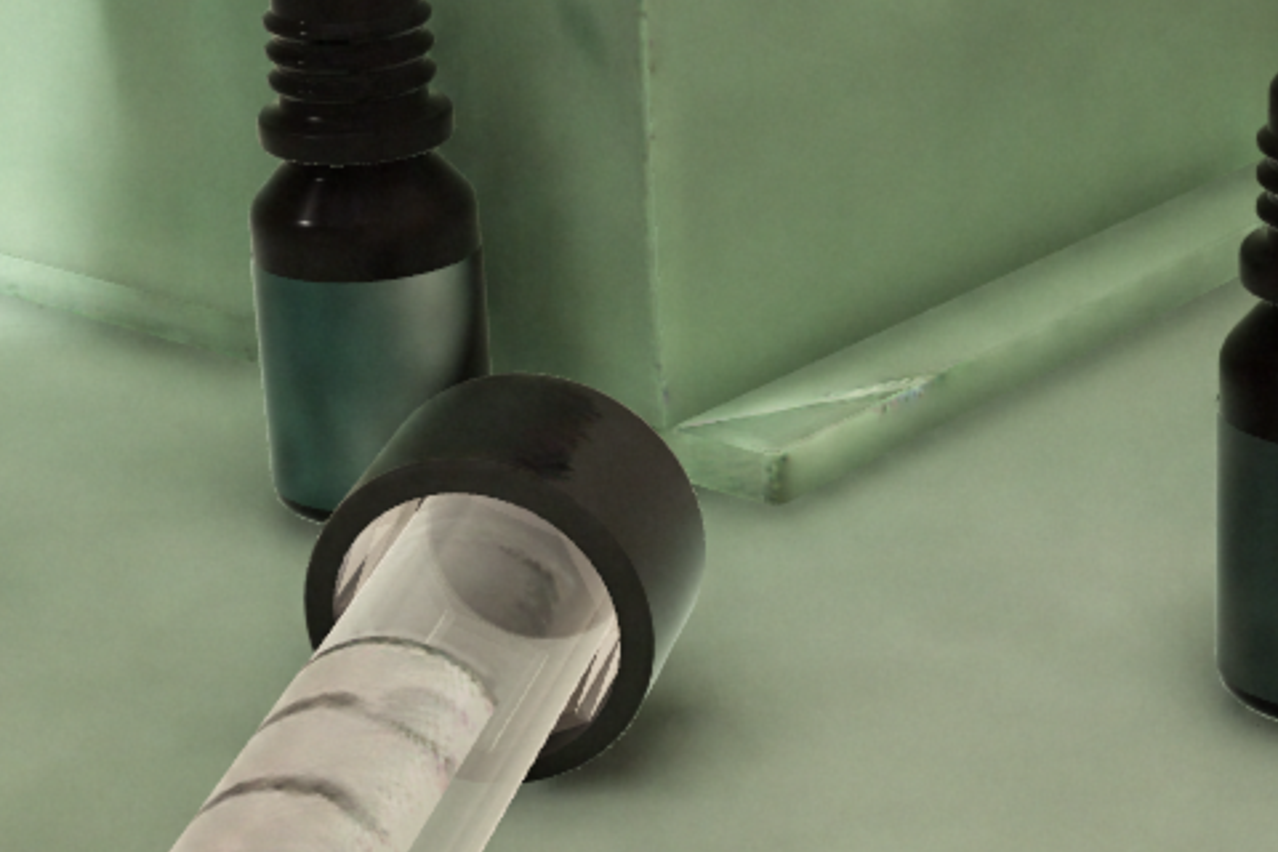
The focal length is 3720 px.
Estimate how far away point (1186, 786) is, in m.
0.319
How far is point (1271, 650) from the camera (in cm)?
32.6
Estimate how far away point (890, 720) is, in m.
0.333
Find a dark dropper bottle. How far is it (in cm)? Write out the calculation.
Pixel: (328, 307)
Opposite edges: (261, 187), (457, 168)
Size in the image = √((457 − 261)² + (187 − 168)²) = 197 px
Physical size ≈ 2.0 cm
Distance from the camera = focal length × physical size / size in the image = 3720 × 2.0 / 197 = 37.8 cm
